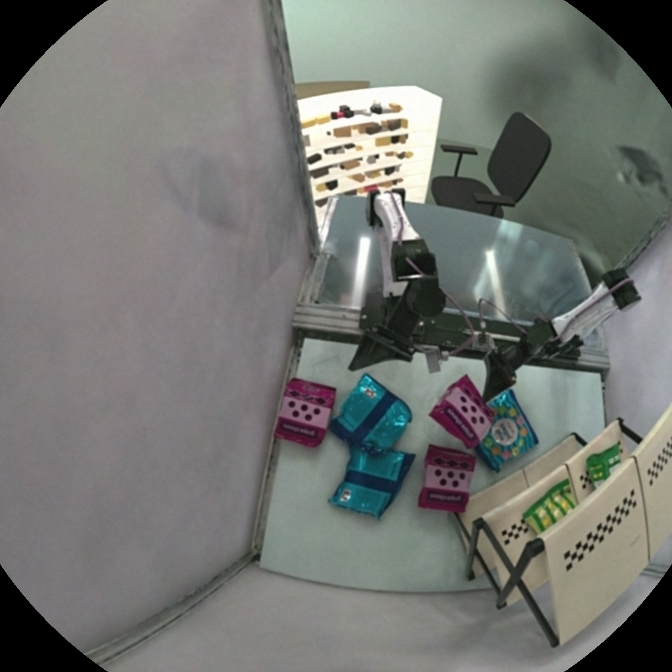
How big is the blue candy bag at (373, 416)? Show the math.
Actual size ≈ 17.7 cm
Edges: (352, 446), (391, 392)
Size in pixels = √((391 − 352)² + (446 − 392)²) = 67 px
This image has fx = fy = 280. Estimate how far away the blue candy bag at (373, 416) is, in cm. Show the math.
Depth = focal length × actual size ÷ size in pixels = 280 × 17.7 ÷ 67 = 74.0 cm
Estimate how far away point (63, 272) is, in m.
0.151
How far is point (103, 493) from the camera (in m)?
0.193
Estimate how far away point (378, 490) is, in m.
0.618
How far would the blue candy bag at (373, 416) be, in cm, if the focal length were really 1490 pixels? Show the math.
Depth = focal length × actual size ÷ size in pixels = 1490 × 17.7 ÷ 67 = 393.6 cm
